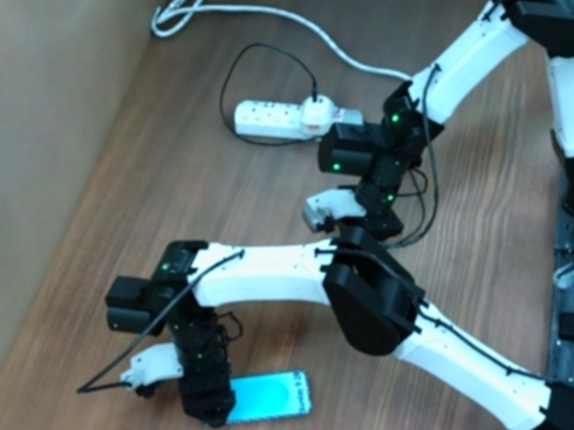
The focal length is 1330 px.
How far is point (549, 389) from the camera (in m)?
1.585
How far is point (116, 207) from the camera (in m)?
2.047
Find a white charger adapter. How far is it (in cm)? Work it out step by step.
Location: (311, 115)
Edge pixels: (299, 115), (332, 115)
Span in the image = 332 - 299 = 33 px
Physical span: about 5.2 cm
Distance = focal length * physical span / span in the image = 1330 * 5.2 / 33 = 209.6 cm
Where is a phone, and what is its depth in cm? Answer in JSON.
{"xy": [267, 393], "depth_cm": 178.0}
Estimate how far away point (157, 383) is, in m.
1.697
